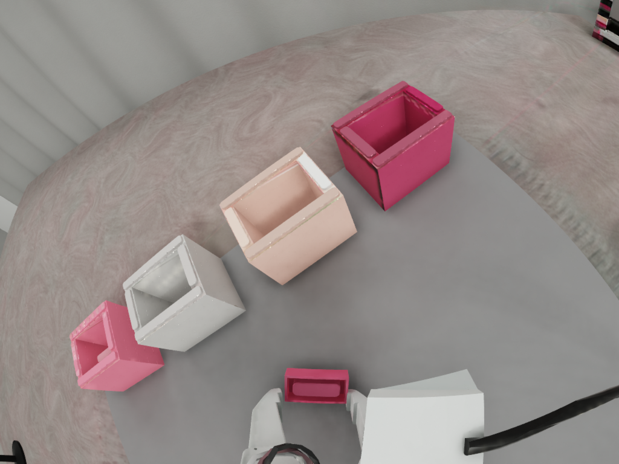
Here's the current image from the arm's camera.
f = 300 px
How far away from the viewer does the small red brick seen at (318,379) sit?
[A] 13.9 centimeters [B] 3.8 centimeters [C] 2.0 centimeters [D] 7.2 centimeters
A
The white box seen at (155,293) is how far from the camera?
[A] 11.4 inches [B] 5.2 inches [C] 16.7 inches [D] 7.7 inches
D
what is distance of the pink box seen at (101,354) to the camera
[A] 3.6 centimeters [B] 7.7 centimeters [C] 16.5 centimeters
C
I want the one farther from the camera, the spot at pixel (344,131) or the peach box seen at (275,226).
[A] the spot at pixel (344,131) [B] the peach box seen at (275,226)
B
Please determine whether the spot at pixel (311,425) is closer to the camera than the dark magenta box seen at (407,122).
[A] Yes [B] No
A
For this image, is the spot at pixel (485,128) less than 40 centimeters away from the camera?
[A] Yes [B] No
A
